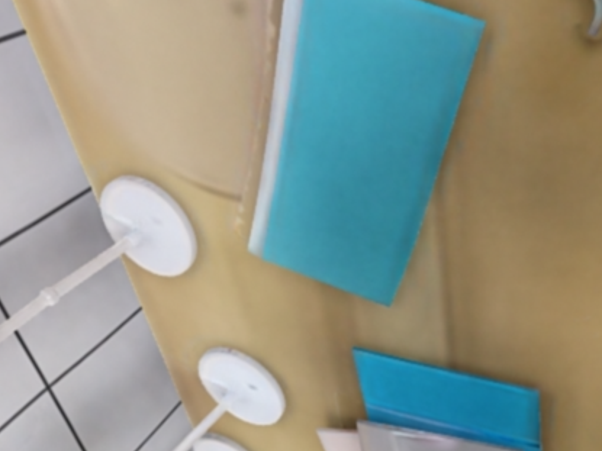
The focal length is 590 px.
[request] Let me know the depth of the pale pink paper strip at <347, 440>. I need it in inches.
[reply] Depth: 13.2 inches.
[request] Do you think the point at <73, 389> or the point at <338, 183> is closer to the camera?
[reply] I'd say the point at <338, 183>.
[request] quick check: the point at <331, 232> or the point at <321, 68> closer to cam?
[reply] The point at <321, 68>, it seems.
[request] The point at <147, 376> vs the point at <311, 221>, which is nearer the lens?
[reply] The point at <311, 221> is the nearer one.
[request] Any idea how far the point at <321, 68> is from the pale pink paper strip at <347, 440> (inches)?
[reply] Best guess: 8.4 inches.
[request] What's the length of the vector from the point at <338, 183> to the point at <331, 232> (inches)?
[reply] Roughly 1.0 inches in a straight line.
